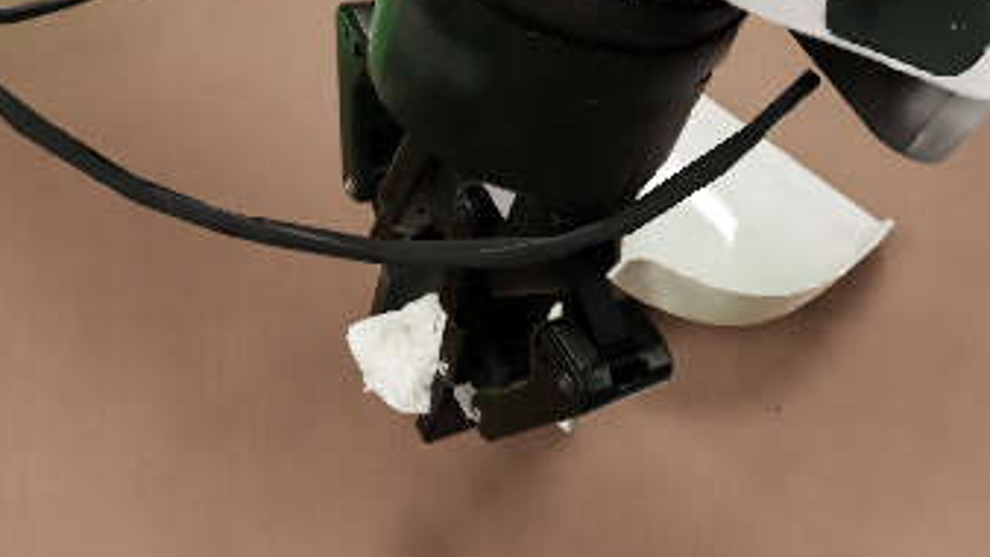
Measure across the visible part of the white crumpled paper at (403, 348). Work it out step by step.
True size ≈ 3.1 cm
Endpoints: (392, 313), (423, 413)
Size in pixels = √((423 - 392)² + (413 - 313)²) = 105 px
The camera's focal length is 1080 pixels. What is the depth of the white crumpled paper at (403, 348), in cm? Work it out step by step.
Depth = focal length · true size / size in pixels = 1080 · 3.1 / 105 = 31.9 cm
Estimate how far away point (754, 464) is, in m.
0.606
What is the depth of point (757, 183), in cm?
69.5
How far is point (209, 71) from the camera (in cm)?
65.7
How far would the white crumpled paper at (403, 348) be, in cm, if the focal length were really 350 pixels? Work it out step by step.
Depth = focal length · true size / size in pixels = 350 · 3.1 / 105 = 10.3 cm
